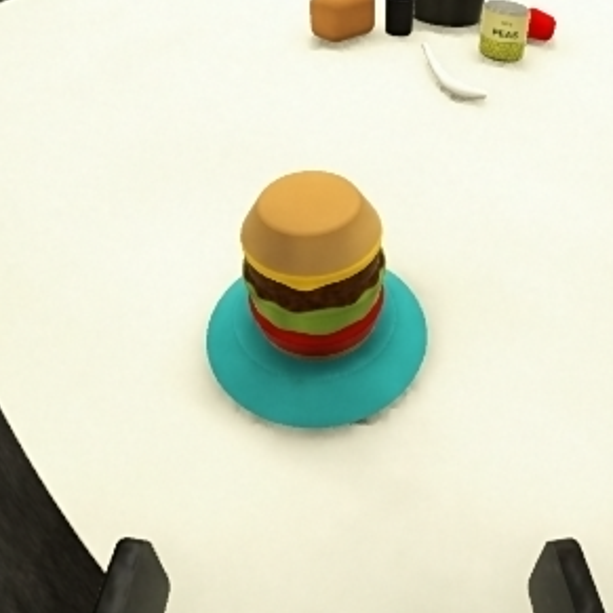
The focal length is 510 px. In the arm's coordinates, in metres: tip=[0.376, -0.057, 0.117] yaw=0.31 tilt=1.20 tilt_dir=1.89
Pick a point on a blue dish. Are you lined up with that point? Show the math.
Blue dish: at (249, 384)
Spot straight below the gripper: (350, 569)
Error right in the picture ≈ -0.039 m
Error up in the picture ≈ 0.069 m
Picture right, in the arm's axes = (cos(yaw), sin(yaw)) = (cos(0.31), sin(0.31)) = (0.952, 0.305)
Picture up, in the arm's axes = (-sin(yaw), cos(yaw)) = (-0.305, 0.952)
Move = error right * picture right + error up * picture up = -0.039 * (0.952, 0.305) + 0.069 * (-0.305, 0.952) = (-0.058, 0.054) m
New position = tip + move = (0.376, -0.057) + (-0.058, 0.054) = (0.318, -0.003) m
Distance to move = sqrt((-0.058)^2 + 0.054^2) = 0.079 m
Lined up (within 0.02 m)? 0.079 >= 0.02, so no
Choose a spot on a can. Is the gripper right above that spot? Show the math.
Can: at (498, 43)
Spot straight below the gripper: (350, 569)
Error right in the picture ≈ 0.136 m
Error up in the picture ≈ 0.405 m
Picture right, in the arm's axes = (cos(yaw), sin(yaw)) = (cos(0.31), sin(0.31)) = (0.952, 0.305)
Picture up, in the arm's axes = (-sin(yaw), cos(yaw)) = (-0.305, 0.952)
Move = error right * picture right + error up * picture up = 0.136 * (0.952, 0.305) + 0.405 * (-0.305, 0.952) = (0.006, 0.427) m
New position = tip + move = (0.376, -0.057) + (0.006, 0.427) = (0.382, 0.370) m
Distance to move = sqrt(0.006^2 + 0.427^2) = 0.427 m
Lined up (within 0.02 m)? 0.427 >= 0.02, so no
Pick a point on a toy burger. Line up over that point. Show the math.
Toy burger: at (327, 249)
Spot straight below the gripper: (350, 569)
Error right in the picture ≈ -0.006 m
Error up in the picture ≈ 0.081 m
Picture right, in the arm's axes = (cos(yaw), sin(yaw)) = (cos(0.31), sin(0.31)) = (0.952, 0.305)
Picture up, in the arm's axes = (-sin(yaw), cos(yaw)) = (-0.305, 0.952)
Move = error right * picture right + error up * picture up = -0.006 * (0.952, 0.305) + 0.081 * (-0.305, 0.952) = (-0.030, 0.075) m
New position = tip + move = (0.376, -0.057) + (-0.030, 0.075) = (0.346, 0.018) m
Distance to move = sqrt((-0.030)^2 + 0.075^2) = 0.081 m
Lined up to begin with (within 0.02 m)? 0.081 >= 0.02, so no
